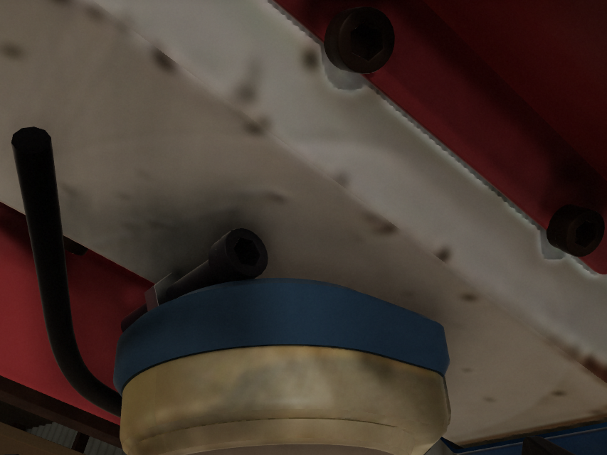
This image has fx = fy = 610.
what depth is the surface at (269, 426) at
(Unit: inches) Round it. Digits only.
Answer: 4
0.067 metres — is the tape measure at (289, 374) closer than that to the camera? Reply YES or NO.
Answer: NO
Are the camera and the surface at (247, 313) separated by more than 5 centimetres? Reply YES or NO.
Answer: YES
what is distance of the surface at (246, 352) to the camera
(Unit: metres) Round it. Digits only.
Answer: 0.10
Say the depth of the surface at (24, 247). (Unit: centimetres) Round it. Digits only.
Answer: 15
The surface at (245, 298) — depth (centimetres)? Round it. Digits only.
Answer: 10
